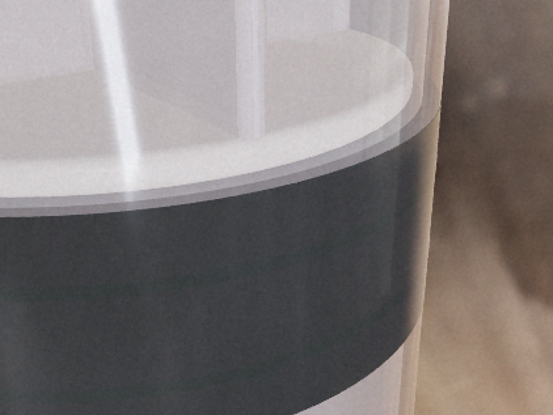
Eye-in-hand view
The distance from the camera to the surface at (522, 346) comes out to 0.099 m.
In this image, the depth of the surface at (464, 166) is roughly 0.092 m.
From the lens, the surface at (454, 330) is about 0.099 m away.
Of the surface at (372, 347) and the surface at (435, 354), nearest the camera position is the surface at (372, 347).
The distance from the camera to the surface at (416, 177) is 0.053 m.
